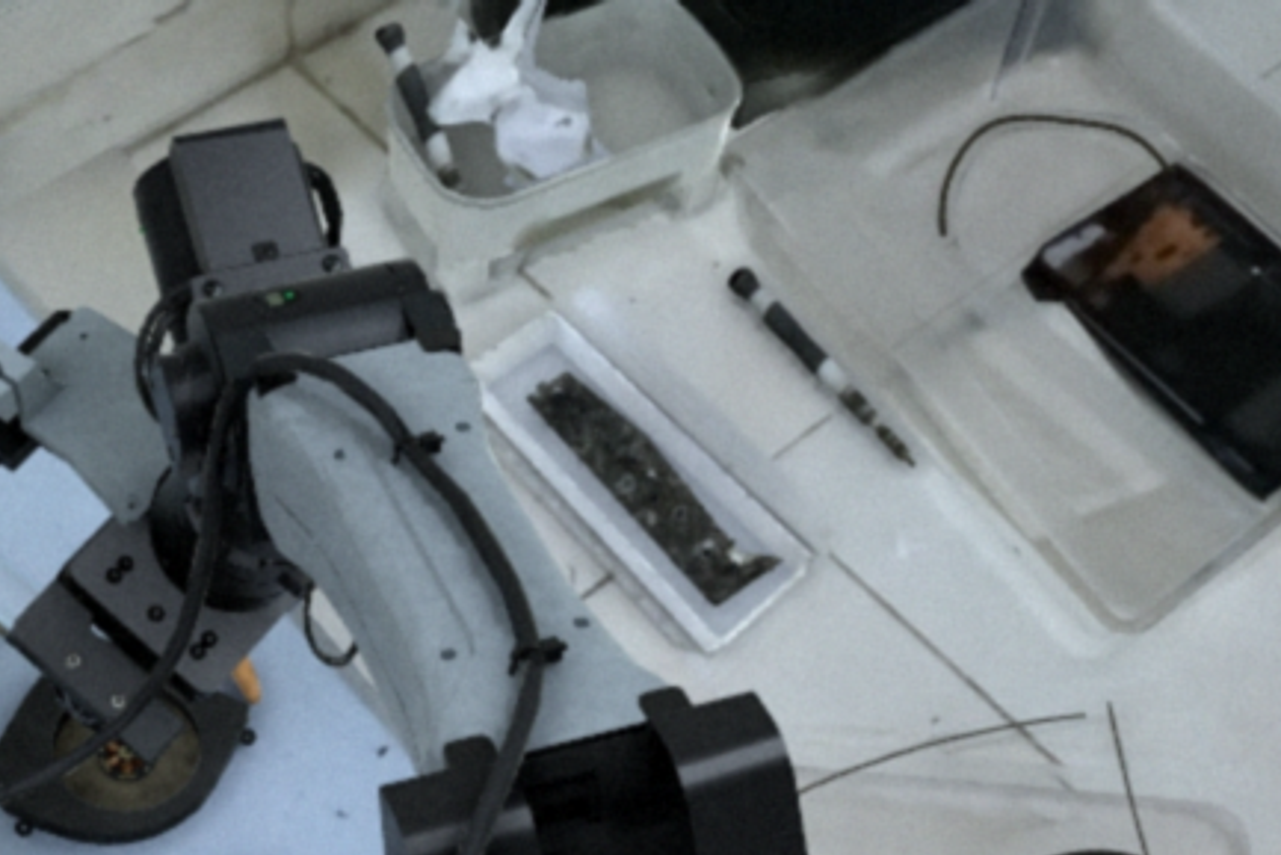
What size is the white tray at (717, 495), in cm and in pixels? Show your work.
Actual size ≈ 21.9 cm
Edge pixels: (498, 343), (764, 609)
Size in pixels = sqrt((764 - 498)^2 + (609 - 343)^2) = 376 px
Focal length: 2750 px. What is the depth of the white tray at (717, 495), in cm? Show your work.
Depth = focal length * actual size / size in pixels = 2750 * 21.9 / 376 = 160.2 cm
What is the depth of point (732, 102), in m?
1.585
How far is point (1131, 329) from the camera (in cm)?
162.2
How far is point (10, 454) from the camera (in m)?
0.939
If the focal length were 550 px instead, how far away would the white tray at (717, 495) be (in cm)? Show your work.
Depth = focal length * actual size / size in pixels = 550 * 21.9 / 376 = 32.0 cm
